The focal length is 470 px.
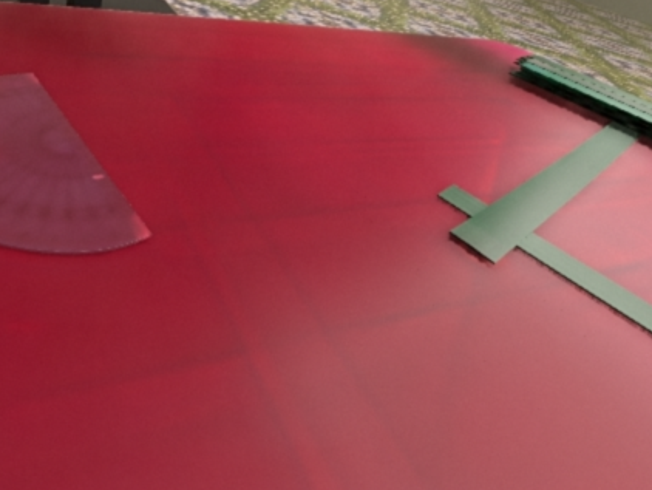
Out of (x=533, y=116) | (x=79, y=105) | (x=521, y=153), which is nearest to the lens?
(x=79, y=105)

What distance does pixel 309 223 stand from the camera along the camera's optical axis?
0.537 feet

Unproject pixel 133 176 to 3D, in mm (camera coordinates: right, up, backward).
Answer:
(-62, 22, -143)

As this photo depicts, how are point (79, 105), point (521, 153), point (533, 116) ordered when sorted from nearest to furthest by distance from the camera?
point (79, 105), point (521, 153), point (533, 116)

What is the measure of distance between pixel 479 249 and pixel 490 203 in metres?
0.041

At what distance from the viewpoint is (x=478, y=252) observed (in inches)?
7.31

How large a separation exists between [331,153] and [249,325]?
0.327 ft

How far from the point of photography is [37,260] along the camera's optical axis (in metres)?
0.107

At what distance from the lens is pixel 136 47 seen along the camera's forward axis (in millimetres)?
213

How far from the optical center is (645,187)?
0.290 m

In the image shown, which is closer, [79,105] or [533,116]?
[79,105]

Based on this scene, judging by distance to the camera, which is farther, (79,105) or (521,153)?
(521,153)

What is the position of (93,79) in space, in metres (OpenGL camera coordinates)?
(-0.099, 0.070, -0.175)

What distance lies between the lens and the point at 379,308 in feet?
0.489

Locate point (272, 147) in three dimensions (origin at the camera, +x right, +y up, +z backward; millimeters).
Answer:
(-22, 40, -190)

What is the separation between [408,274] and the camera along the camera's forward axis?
16.5 centimetres

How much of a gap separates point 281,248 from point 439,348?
4.6 centimetres

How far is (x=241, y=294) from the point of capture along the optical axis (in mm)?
130

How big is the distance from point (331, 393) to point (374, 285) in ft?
0.135

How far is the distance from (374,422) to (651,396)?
8.3 cm

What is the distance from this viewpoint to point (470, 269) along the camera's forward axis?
7.09 inches

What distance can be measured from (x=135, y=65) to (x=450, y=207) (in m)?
0.147
